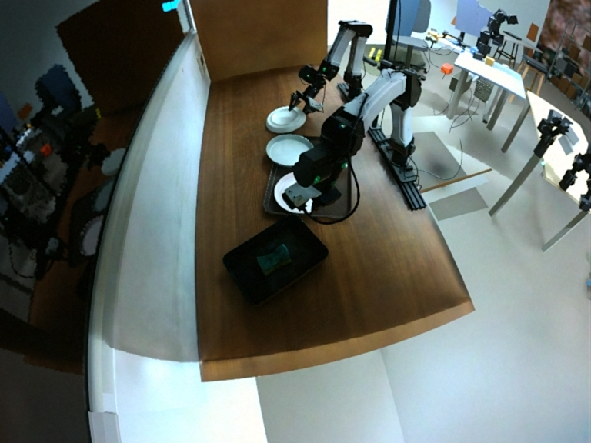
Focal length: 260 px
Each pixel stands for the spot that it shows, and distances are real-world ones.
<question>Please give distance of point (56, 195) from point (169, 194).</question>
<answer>39.9 centimeters</answer>
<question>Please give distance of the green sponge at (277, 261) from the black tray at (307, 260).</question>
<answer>8.8 centimeters</answer>
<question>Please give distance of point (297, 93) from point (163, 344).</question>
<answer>105.8 centimeters</answer>
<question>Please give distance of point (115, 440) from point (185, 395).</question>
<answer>26.4 centimeters</answer>
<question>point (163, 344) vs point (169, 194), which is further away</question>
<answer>Looks like point (169, 194).</answer>
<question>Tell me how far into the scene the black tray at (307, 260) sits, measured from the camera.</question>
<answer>It's about 75.9 centimeters away.</answer>
